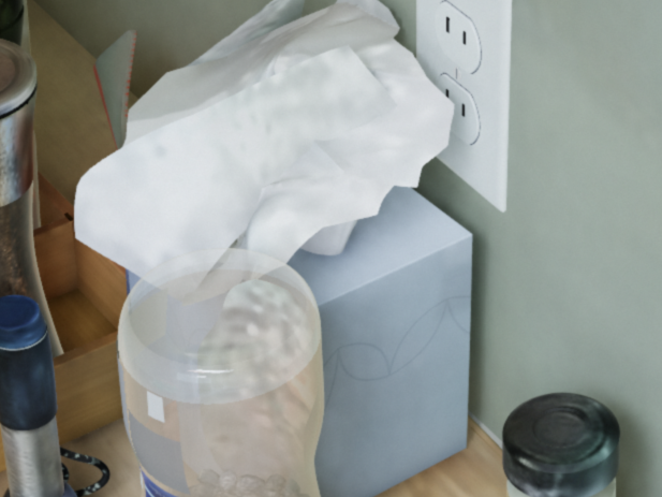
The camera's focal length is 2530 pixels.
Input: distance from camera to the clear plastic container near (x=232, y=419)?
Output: The depth of the clear plastic container near (x=232, y=419) is 99.2 cm.
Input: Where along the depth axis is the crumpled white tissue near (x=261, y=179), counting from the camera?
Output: The z-distance from the camera to the crumpled white tissue near (x=261, y=179) is 108.2 cm.
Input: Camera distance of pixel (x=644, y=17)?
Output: The image puts pixel (x=644, y=17) at a depth of 99.6 cm.
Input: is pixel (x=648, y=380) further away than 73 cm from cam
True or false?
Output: true
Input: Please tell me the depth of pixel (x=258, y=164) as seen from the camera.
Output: The depth of pixel (x=258, y=164) is 108.1 cm.
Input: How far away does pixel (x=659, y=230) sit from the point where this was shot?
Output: Pixel (x=659, y=230) lies at roughly 104.3 cm from the camera.
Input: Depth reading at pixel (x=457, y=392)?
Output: In camera coordinates, pixel (x=457, y=392) has a depth of 119.8 cm.
